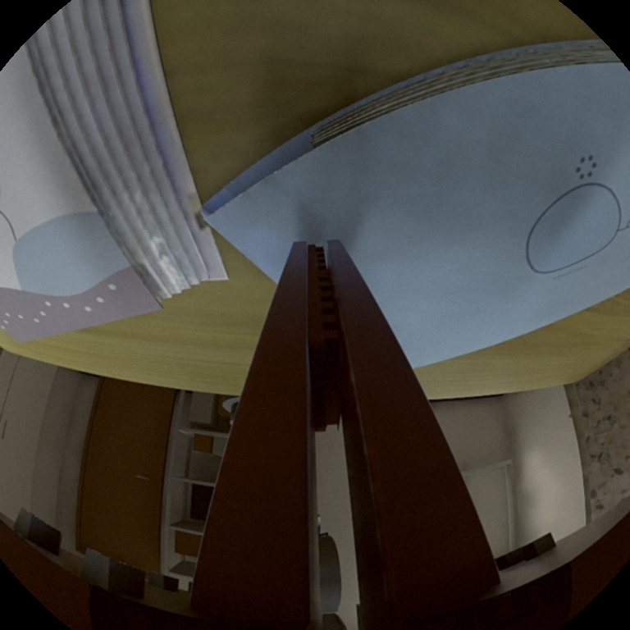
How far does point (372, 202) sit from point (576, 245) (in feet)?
0.30

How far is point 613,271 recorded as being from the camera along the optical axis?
0.08 m

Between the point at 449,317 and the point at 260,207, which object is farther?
the point at 449,317

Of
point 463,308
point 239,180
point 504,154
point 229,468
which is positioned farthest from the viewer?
point 463,308

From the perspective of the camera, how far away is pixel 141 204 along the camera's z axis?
75 millimetres

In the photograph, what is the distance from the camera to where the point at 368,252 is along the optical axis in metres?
0.09

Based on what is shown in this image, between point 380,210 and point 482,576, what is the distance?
7.9 cm

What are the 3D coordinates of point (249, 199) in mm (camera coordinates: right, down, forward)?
(-18, -32, 70)

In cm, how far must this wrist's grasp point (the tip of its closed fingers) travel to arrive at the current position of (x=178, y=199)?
6.1

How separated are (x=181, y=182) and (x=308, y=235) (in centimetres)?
4.9

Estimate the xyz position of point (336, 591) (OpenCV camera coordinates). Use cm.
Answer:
(2.5, 31.7, 20.0)

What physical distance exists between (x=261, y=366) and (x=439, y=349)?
13.8cm

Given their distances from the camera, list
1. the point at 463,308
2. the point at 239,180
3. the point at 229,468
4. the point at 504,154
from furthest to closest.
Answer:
the point at 463,308 → the point at 239,180 → the point at 504,154 → the point at 229,468

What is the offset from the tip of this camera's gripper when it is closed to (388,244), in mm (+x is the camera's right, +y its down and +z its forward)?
(22, -12, 5)

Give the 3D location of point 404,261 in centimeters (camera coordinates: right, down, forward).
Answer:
(3.1, -1.8, 8.9)

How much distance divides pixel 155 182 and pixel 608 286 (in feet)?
0.74

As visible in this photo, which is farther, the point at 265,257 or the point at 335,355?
the point at 265,257

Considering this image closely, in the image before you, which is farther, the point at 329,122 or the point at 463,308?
the point at 463,308

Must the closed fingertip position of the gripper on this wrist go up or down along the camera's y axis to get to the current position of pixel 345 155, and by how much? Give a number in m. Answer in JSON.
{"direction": "up", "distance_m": 0.029}

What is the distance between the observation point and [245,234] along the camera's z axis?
81mm

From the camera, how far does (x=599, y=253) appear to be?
74 mm

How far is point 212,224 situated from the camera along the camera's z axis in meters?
0.08

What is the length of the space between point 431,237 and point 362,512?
0.08 meters

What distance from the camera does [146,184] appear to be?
0.07 metres

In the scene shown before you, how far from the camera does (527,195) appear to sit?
61mm

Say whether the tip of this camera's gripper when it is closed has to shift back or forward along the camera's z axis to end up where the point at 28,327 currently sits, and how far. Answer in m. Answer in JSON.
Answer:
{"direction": "forward", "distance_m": 0.018}

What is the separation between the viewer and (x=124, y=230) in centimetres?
7.7
